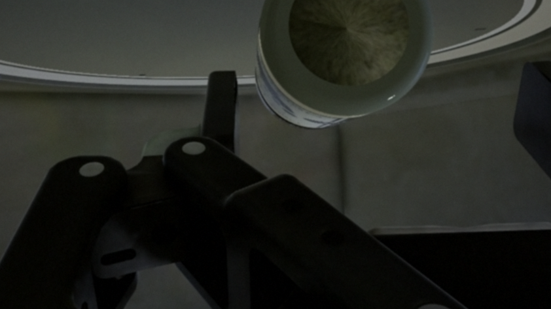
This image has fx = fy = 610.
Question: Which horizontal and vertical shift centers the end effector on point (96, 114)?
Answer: 13.2cm left; 11.5cm down.

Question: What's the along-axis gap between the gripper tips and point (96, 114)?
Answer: Approx. 21.1cm.

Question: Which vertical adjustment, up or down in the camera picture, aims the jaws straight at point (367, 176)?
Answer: Down.

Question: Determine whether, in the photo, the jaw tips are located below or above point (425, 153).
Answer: Above.

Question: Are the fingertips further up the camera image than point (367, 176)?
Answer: Yes.

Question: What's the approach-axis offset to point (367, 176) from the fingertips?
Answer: Approx. 23.6cm.

